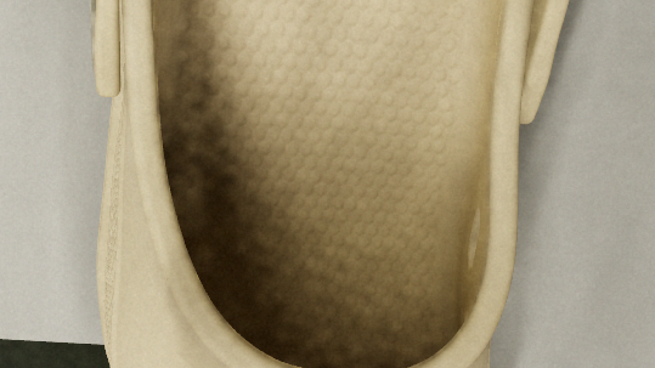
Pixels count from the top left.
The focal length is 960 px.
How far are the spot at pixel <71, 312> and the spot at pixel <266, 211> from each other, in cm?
That's roughly 8.2 cm.

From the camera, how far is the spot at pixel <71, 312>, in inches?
It's 11.3 in away.

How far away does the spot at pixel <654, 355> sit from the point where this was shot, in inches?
I'd estimate 11.8 in.

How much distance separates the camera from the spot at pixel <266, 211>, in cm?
Looks like 24.4 cm.

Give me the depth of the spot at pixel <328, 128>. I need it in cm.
I'd say 22.9 cm.

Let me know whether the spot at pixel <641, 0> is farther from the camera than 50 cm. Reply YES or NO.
NO

